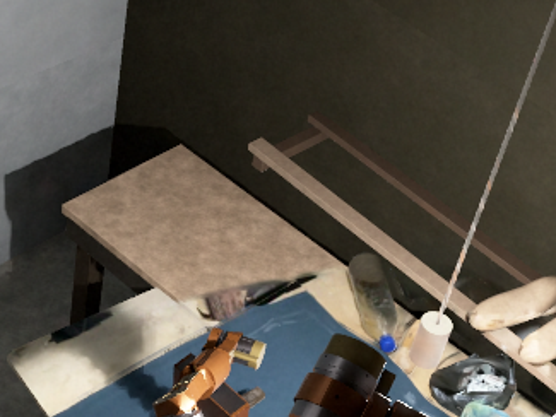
Between the surface at 473,212 and the surface at 257,178, what's closest to the camera?
=> the surface at 473,212
Along the camera's optical axis, how much farther is the surface at 171,134 than the surface at 396,209?
=> 0.45 metres
Which is nearest the camera out of the surface at 168,23 and the surface at 180,368?
=> the surface at 180,368
